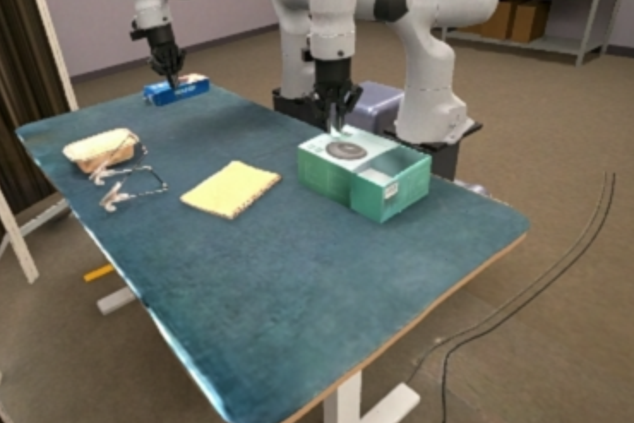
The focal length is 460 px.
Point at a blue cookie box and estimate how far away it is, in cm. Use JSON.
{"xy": [197, 84], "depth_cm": 168.4}
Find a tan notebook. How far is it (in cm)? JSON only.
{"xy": [230, 202], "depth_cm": 103.4}
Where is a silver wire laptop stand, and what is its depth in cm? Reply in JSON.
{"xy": [112, 194], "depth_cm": 104.3}
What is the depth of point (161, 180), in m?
1.17
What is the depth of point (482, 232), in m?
0.88
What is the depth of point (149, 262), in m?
0.89
